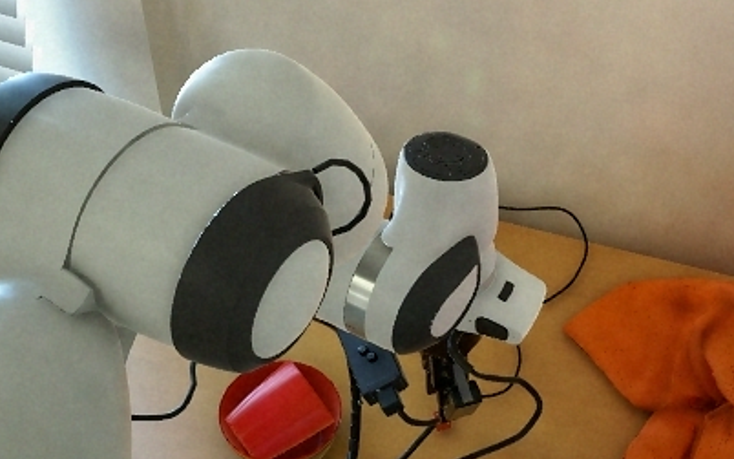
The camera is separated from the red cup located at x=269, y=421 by 1.34m.
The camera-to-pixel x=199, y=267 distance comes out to 0.70m.
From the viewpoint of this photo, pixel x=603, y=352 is 1.47m away.
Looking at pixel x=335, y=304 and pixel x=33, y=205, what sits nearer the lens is pixel x=33, y=205.
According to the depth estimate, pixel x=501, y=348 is 1.49m from the camera.
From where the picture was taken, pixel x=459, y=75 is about 1.52m away.
